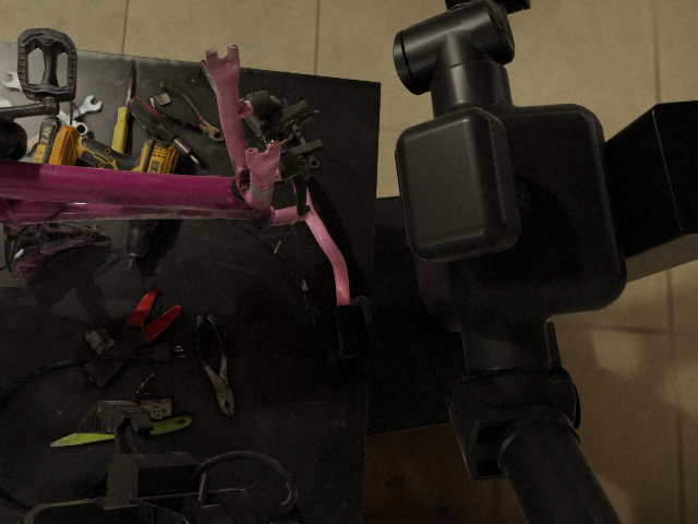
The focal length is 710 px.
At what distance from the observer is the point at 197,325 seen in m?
1.181

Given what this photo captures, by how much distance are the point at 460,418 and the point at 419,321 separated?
93.2cm

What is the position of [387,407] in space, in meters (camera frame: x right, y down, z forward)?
(0.092, 0.346, 1.681)

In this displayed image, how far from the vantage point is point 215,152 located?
49.56 inches

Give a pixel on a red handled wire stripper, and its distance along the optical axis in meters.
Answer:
[131, 332], 1.160 meters

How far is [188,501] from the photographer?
0.488 m

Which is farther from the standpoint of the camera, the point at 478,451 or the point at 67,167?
the point at 67,167

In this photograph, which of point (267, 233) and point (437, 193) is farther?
point (267, 233)

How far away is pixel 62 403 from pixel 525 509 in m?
0.771

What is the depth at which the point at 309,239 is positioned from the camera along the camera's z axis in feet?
4.103

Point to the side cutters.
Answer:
(207,128)

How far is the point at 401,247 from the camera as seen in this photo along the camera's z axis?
176.8 cm

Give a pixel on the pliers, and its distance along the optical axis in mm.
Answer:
(220, 386), 1168 mm

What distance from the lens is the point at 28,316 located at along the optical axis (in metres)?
1.157

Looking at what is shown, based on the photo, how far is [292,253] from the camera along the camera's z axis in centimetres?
124.1

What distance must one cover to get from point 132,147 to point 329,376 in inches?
20.70

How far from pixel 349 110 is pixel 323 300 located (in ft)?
1.179

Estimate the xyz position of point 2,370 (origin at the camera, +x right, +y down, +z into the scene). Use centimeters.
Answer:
(-55.5, 17.4, 113.5)

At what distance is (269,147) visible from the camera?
653 millimetres

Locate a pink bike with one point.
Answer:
(38, 231)

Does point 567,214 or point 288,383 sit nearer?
point 567,214
